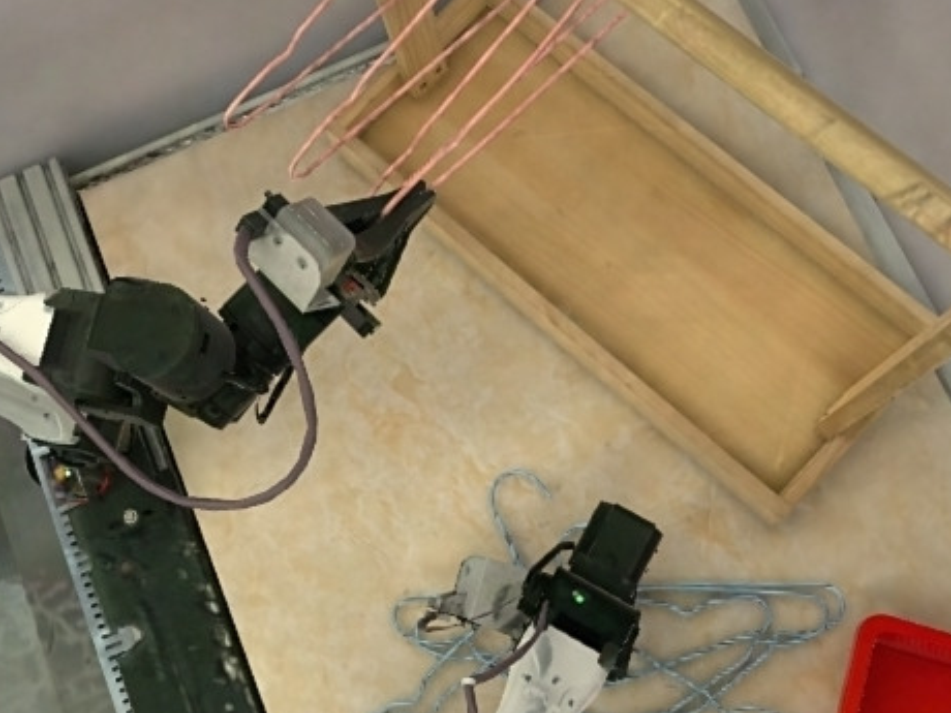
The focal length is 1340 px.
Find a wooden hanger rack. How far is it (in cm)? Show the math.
Location: (619, 199)
Opposite edges: (603, 382), (770, 186)
Apparent span = sqrt((770 - 603)^2 + (382 - 186)^2) = 257 px
Actual span: about 24.5 cm
Depth = focal length * actual span / apparent span = 1340 * 24.5 / 257 = 127.7 cm
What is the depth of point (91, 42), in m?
1.277
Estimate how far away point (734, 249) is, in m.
1.309
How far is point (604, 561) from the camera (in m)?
1.042
